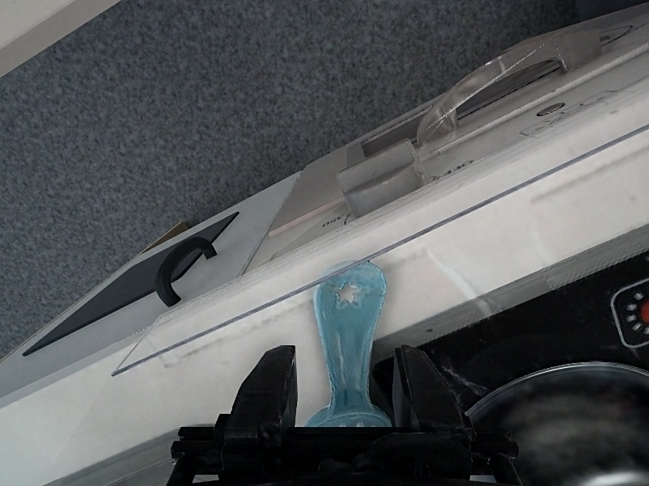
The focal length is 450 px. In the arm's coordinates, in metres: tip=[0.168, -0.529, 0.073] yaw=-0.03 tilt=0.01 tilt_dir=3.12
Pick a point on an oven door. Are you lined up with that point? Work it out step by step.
Oven door: at (553, 76)
Going straight down, the gripper lands at: (344, 354)
Offset right in the image ≈ 0.134 m
Offset up in the image ≈ 0.107 m
Image right, in the arm's axes = (cos(yaw), sin(yaw)) = (cos(-0.03), sin(-0.03)) = (1.000, -0.030)
Image up, in the arm's axes = (-sin(yaw), cos(yaw)) = (0.030, 1.000)
Move = offset right × image right + offset up × image up = 0.134 × (1.000, -0.030) + 0.107 × (0.030, 1.000) = (0.137, 0.103) m
Goal = tip + move = (0.168, -0.529) + (0.137, 0.103) = (0.305, -0.426) m
Length of the move = √(0.137² + 0.103²) = 0.171 m
Lined up (within 0.02 m)? 0.171 ≥ 0.02, so no
